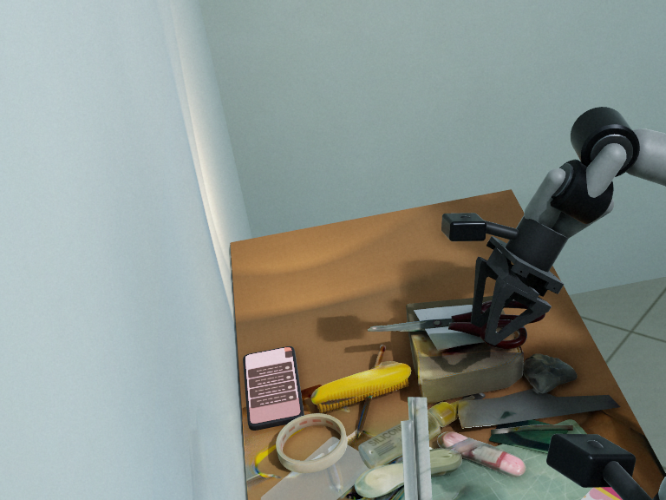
**Question:** I'd like the distance from the camera to the smartphone. Round it.
**Answer:** 1.4 m.

**Question:** Before I pick it up, is the yellow brush wider than 0.016 m?
**Answer:** Yes.

